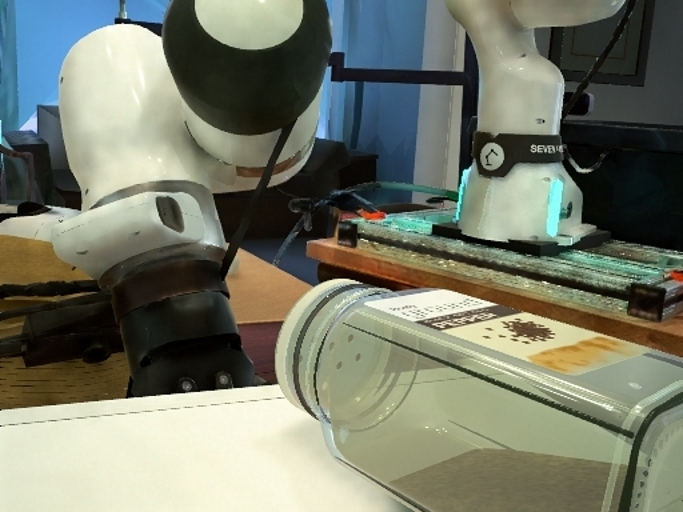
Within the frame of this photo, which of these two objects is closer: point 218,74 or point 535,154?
point 218,74

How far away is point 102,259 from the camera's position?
1.448 ft

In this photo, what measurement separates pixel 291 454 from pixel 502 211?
0.827m

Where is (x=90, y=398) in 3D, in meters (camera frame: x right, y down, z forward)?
(-0.195, 0.110, 0.575)

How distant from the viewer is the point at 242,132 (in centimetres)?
45.7

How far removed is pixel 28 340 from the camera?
0.503 m

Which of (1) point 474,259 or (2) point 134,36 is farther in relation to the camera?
(1) point 474,259

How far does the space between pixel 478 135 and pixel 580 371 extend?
887 millimetres

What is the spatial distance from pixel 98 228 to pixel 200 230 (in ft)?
0.237

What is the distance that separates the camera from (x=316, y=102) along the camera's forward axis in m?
0.480

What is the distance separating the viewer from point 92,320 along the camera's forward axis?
1.691ft

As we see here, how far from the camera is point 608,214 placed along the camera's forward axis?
3.619 feet

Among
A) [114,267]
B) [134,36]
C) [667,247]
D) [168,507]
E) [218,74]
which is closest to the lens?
[168,507]

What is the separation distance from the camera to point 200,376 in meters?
0.470

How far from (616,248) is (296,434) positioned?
949 millimetres

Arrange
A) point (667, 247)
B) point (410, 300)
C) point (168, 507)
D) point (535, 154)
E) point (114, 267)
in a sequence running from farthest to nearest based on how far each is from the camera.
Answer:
point (667, 247) > point (535, 154) > point (114, 267) > point (410, 300) > point (168, 507)

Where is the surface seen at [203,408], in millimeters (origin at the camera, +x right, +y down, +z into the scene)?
(-40, 44, 213)

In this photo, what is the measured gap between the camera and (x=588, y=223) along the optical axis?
1131 millimetres

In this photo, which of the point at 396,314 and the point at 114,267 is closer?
the point at 396,314

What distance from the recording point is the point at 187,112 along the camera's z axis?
0.481 m

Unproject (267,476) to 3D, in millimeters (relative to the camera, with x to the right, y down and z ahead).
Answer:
(-18, 53, 177)

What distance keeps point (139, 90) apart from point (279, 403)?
0.334m

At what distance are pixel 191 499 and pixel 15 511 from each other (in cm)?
3.6
